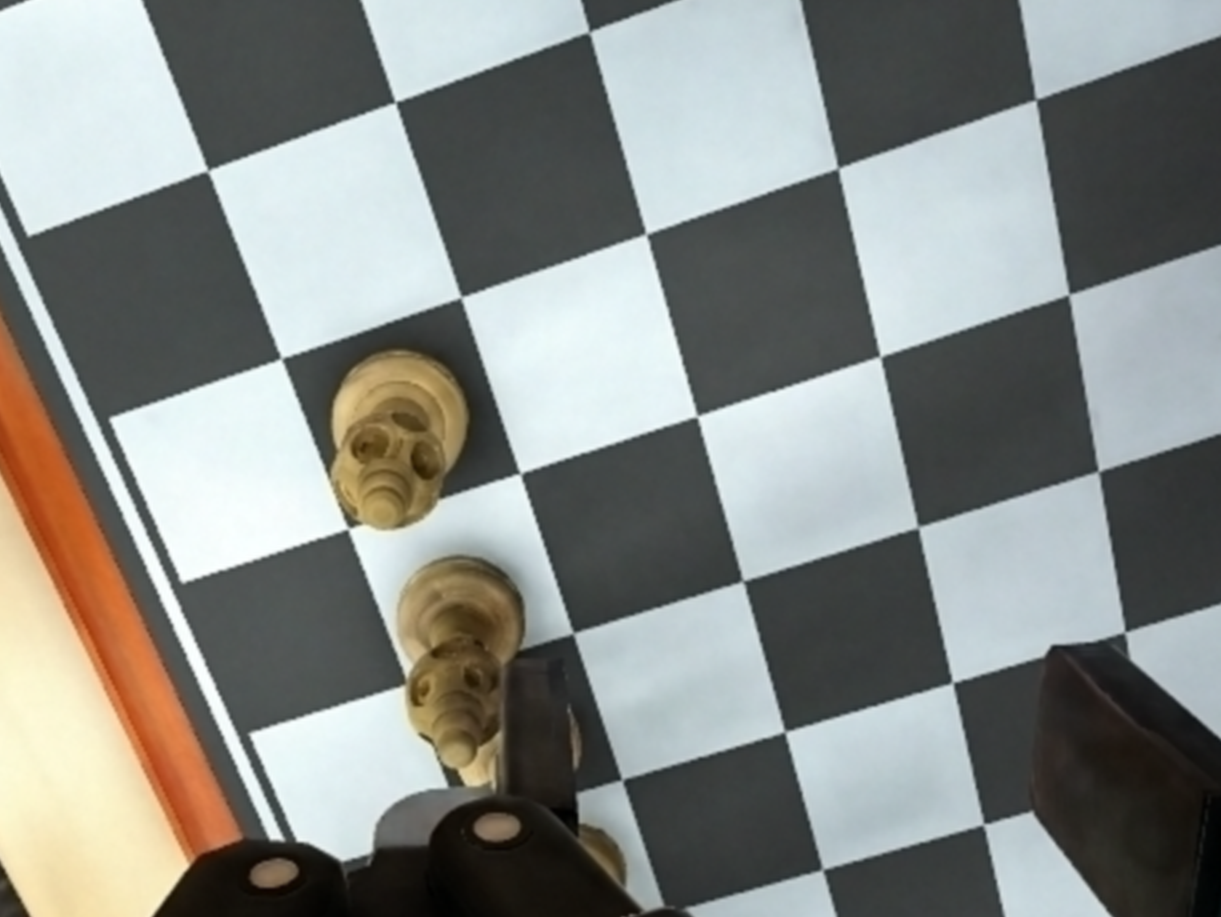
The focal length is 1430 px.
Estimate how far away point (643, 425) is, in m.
0.304
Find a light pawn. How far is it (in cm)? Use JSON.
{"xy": [382, 478], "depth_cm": 24.7}
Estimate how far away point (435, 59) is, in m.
0.276
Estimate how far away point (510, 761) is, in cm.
13.8
